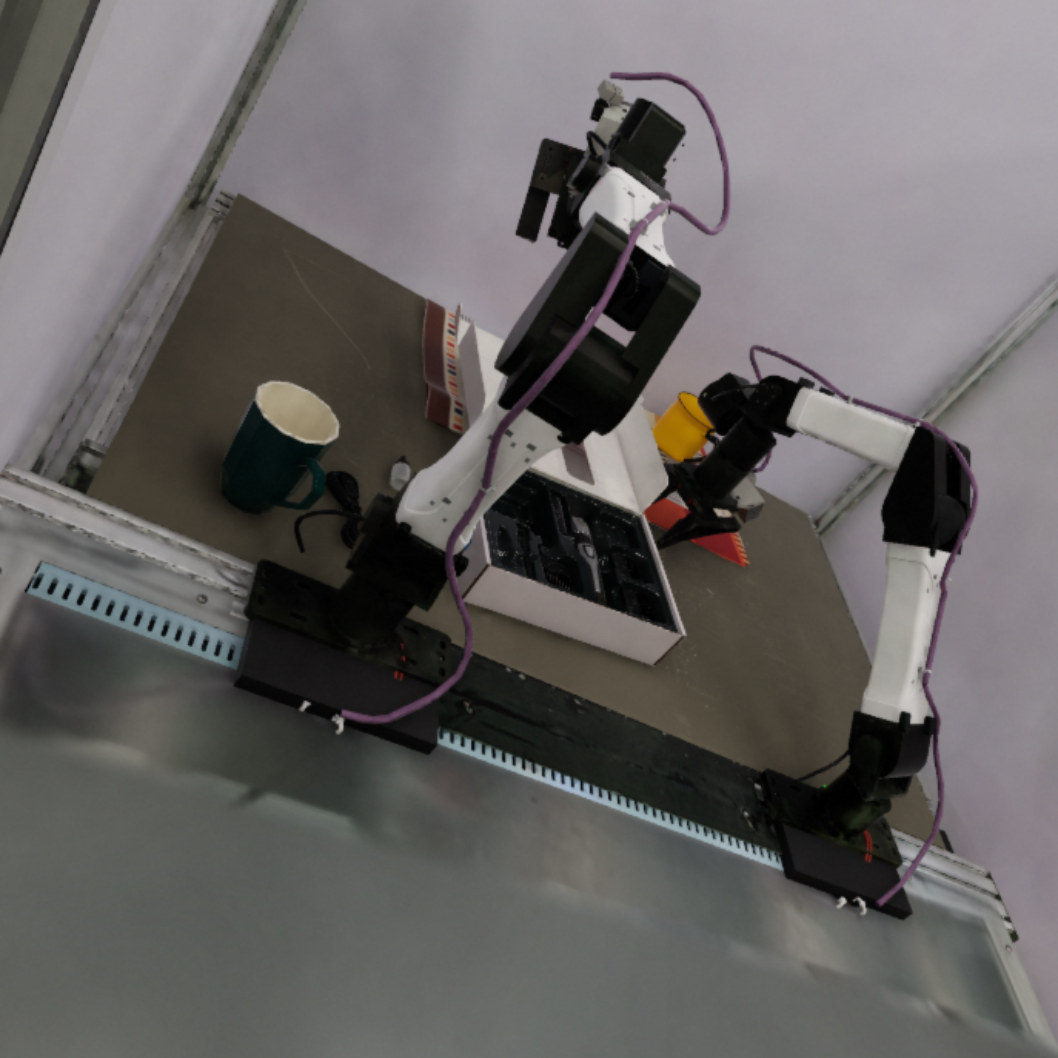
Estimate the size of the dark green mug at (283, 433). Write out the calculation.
Actual span ≈ 12.8 cm
Edge pixels: (264, 514), (295, 385)
Span in the image = √((295 − 264)² + (514 − 385)²) = 133 px
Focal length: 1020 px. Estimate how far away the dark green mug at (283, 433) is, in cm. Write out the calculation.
Distance = focal length × actual span / span in the image = 1020 × 12.8 / 133 = 98.2 cm
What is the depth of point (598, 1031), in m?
0.80
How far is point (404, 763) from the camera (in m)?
0.88
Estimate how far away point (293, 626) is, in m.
0.88
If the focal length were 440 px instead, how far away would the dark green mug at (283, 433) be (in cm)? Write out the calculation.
Distance = focal length × actual span / span in the image = 440 × 12.8 / 133 = 42.3 cm
